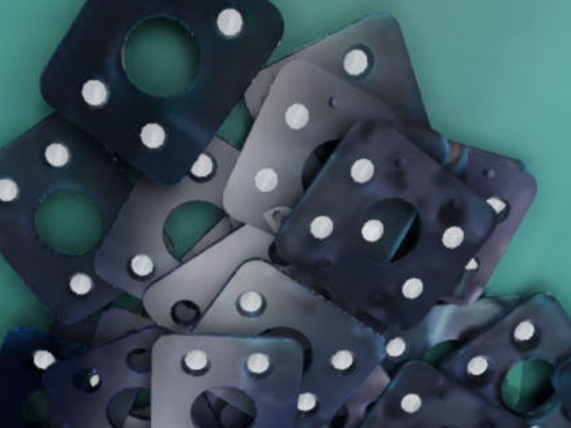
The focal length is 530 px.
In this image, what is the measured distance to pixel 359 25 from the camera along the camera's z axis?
0.15 m

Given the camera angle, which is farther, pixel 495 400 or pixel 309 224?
pixel 495 400

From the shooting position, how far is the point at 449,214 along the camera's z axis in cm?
15.8

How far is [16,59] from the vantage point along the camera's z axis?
0.14 meters

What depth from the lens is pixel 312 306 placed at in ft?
0.51

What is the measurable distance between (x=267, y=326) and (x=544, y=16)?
0.12 m

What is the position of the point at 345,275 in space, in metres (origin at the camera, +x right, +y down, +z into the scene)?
(0.017, 0.019, 0.155)

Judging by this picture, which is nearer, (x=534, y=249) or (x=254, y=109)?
(x=254, y=109)

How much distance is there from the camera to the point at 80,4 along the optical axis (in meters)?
0.14

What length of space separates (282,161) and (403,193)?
0.04 metres

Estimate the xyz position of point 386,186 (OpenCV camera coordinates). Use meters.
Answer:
(0.028, -0.007, 0.152)

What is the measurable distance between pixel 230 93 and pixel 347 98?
0.104 feet

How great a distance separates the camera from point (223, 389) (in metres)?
0.16

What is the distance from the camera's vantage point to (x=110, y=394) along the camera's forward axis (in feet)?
0.52

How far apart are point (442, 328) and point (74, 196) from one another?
4.93 inches

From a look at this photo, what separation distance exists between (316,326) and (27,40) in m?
0.11

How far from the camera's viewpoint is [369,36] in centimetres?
15.1

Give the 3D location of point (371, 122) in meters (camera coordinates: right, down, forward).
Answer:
(0.022, -0.023, 0.147)

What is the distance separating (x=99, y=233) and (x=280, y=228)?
5.7 centimetres

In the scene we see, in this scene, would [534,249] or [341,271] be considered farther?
[534,249]

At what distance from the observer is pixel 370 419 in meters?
0.17
